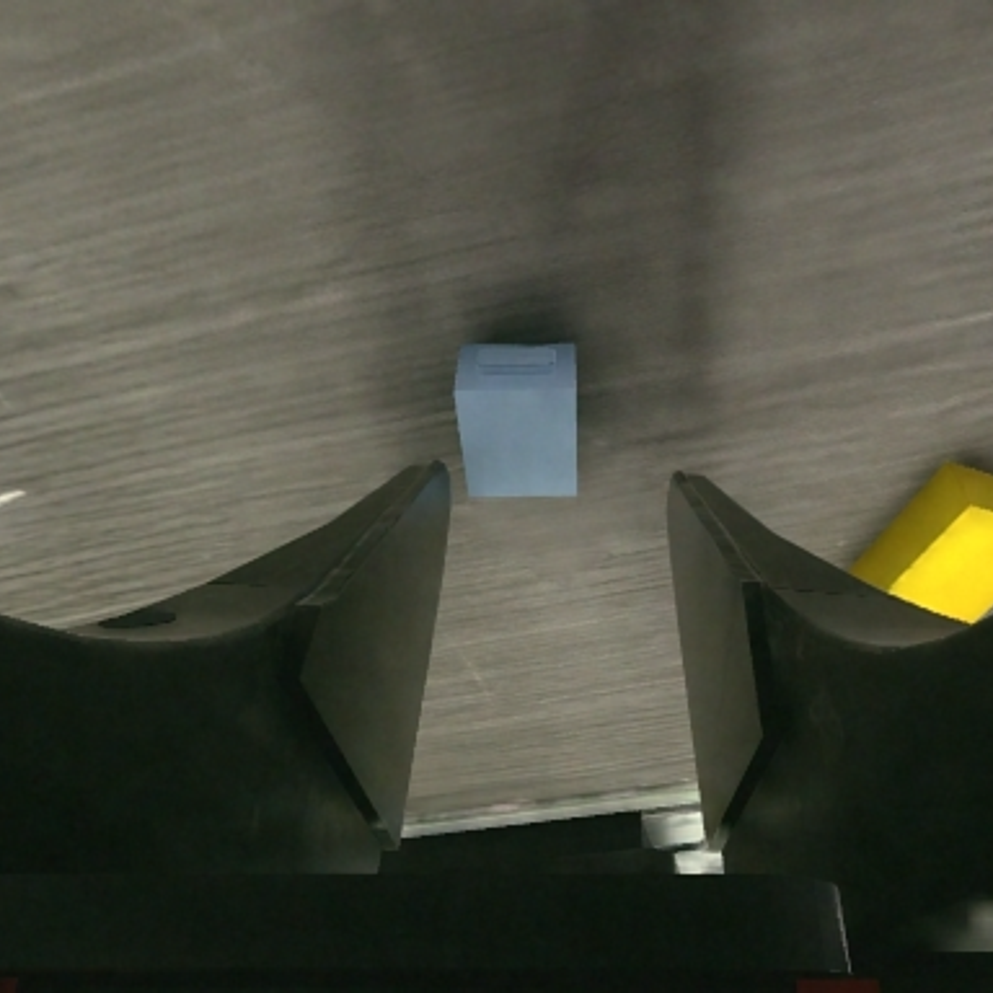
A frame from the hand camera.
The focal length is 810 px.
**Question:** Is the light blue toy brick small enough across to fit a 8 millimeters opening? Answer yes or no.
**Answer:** No

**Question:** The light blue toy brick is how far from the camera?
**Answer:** Approximately 142 millimeters

